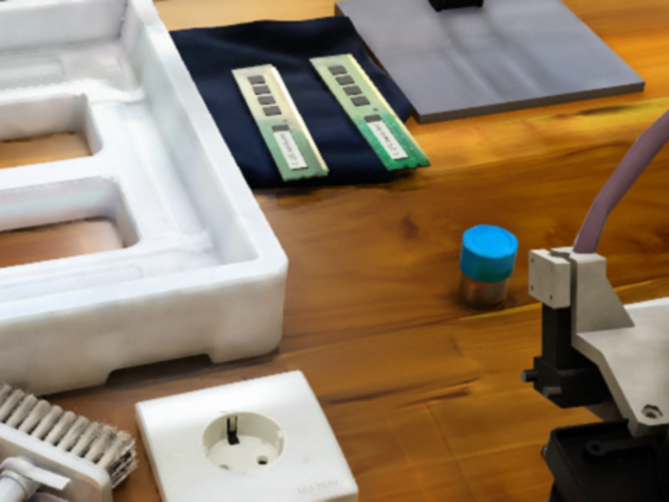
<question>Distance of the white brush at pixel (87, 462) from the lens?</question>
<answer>It's about 548 mm away.</answer>
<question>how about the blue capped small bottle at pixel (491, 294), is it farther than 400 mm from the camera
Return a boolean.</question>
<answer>True</answer>
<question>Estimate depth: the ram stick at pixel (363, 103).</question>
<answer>I'd say 822 mm.</answer>
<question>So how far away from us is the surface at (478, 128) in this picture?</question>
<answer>Depth: 845 mm.</answer>
